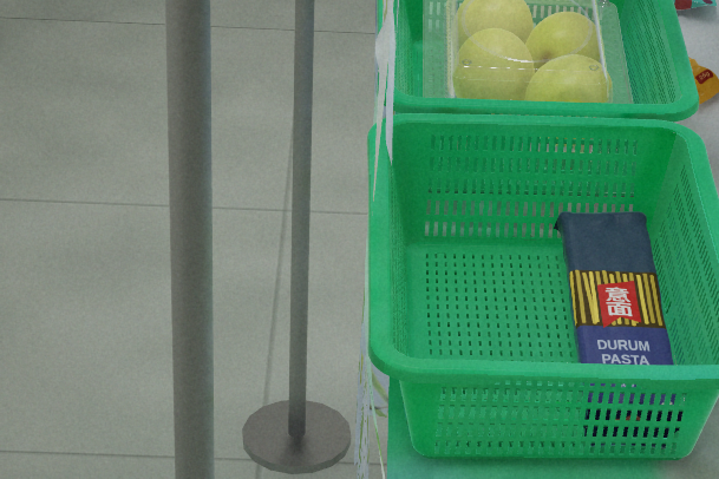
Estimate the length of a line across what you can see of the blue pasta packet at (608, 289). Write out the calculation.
Real span ≈ 7.3 cm
Edge pixels: (569, 297), (658, 281)
Apparent span = √((658 - 569)² + (297 - 281)²) = 90 px
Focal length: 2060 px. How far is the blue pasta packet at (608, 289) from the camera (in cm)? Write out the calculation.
Depth = focal length × real span / apparent span = 2060 × 7.3 / 90 = 167.1 cm
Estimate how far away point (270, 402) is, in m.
2.714
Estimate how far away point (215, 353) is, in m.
2.800
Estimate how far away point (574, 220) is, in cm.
165.5
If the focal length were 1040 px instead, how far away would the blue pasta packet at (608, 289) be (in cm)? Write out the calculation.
Depth = focal length × real span / apparent span = 1040 × 7.3 / 90 = 84.4 cm
